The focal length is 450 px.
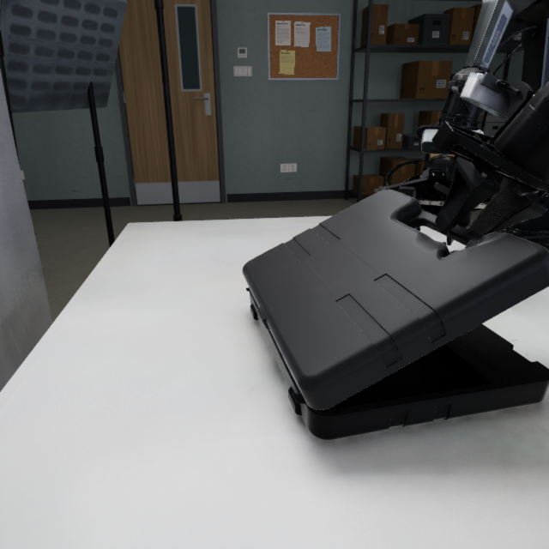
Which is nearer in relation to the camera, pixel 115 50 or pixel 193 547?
pixel 193 547

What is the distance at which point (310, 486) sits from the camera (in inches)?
12.08

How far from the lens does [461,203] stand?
425 millimetres

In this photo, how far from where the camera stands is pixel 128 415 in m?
0.379

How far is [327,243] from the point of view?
50.4 centimetres

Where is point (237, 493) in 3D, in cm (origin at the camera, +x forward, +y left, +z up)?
(30.2, 2.5, -14.7)

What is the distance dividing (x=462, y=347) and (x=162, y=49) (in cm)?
114.9

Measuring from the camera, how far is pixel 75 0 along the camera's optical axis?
112.0 cm

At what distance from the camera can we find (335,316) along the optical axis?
374mm

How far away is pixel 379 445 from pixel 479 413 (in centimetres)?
9.4

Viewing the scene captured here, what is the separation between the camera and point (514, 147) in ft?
1.249

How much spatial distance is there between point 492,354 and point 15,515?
39.2cm

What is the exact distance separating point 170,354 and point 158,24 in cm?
106.3

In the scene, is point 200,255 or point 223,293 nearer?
point 223,293

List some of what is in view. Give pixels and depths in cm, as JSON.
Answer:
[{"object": "black carrying case", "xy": [363, 346], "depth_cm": 32.8}]

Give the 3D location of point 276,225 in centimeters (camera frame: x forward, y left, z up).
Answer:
(96.0, -0.5, 10.5)

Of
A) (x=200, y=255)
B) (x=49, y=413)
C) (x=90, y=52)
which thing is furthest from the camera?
(x=90, y=52)

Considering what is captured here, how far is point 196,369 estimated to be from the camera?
443mm
